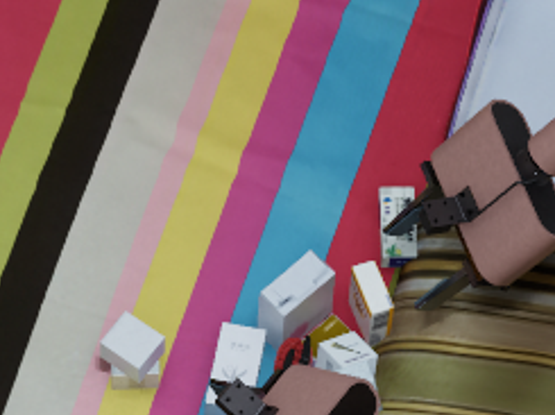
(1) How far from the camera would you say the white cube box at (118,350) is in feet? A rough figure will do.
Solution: 14
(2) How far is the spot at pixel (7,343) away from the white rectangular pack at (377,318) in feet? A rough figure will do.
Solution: 1
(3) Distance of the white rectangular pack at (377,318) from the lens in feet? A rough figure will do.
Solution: 14
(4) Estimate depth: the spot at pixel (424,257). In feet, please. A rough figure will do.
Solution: 14
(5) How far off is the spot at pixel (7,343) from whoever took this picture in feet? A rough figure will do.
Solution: 14
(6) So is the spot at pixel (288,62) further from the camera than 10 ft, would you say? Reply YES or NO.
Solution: YES.
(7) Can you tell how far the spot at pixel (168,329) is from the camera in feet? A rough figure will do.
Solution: 14
